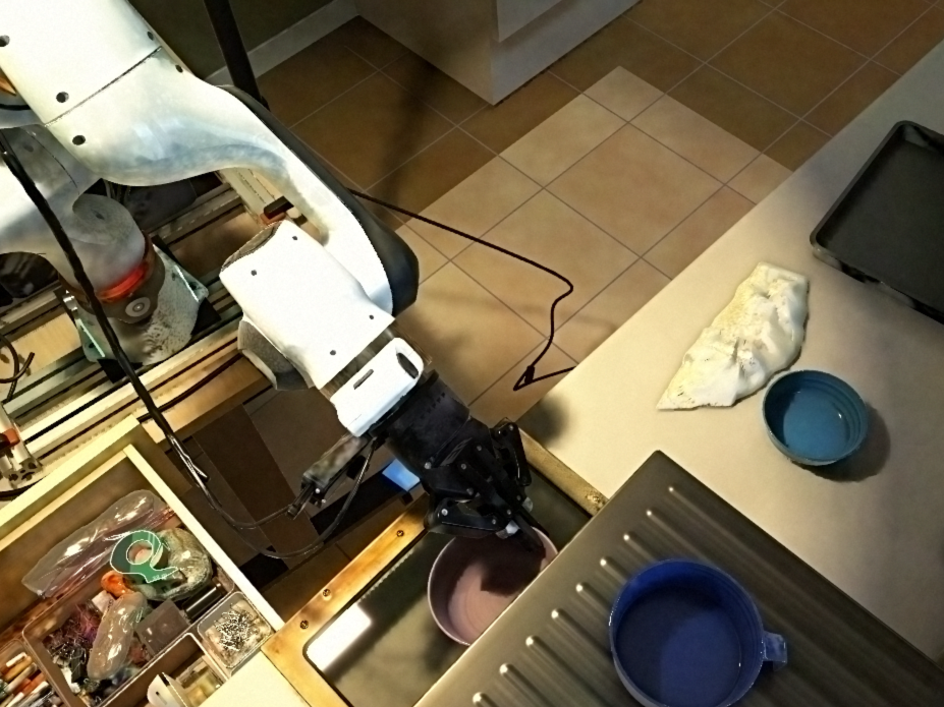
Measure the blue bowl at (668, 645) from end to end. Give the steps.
Physical size ≈ 10.8 cm
Opposite edges: (631, 577), (738, 699)
Apparent size = √((738 − 631)² + (699 − 577)²) = 162 px
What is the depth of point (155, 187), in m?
1.332
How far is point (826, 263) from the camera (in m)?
1.170
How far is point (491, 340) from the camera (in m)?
2.237
